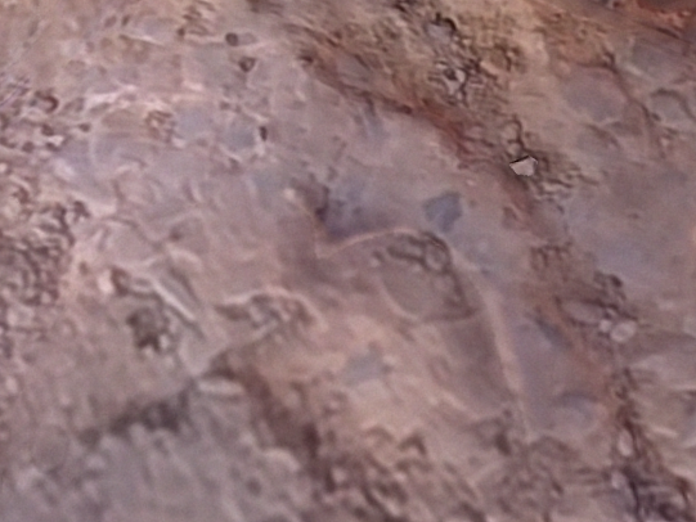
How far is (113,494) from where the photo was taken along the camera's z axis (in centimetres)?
23.9

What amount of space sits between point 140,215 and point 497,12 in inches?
7.75

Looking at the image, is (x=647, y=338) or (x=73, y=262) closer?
(x=647, y=338)

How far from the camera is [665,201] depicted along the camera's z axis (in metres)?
0.246

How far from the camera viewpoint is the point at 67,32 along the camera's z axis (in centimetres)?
29.5

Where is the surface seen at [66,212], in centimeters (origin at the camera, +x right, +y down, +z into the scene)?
(-13.6, -2.4, 27.7)

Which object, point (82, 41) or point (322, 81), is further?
point (82, 41)

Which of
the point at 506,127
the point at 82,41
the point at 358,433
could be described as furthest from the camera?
the point at 82,41

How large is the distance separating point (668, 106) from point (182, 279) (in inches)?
8.98

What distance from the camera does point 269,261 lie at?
257mm

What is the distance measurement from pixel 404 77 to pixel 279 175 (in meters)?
0.077

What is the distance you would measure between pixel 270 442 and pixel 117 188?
0.134 m

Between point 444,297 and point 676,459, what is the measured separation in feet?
0.326

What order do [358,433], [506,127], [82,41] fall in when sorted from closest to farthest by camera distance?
1. [358,433]
2. [506,127]
3. [82,41]

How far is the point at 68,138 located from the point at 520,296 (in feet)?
0.743

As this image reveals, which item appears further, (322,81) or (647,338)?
(322,81)

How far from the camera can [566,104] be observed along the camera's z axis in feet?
0.849

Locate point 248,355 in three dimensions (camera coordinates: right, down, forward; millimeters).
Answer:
(-41, 37, 249)

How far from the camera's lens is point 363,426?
239mm

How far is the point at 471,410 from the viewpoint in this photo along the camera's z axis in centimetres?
23.9

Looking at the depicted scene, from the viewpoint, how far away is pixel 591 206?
24.8 cm

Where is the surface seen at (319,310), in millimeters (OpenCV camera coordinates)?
(-12, 19, 251)

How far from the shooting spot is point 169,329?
257mm
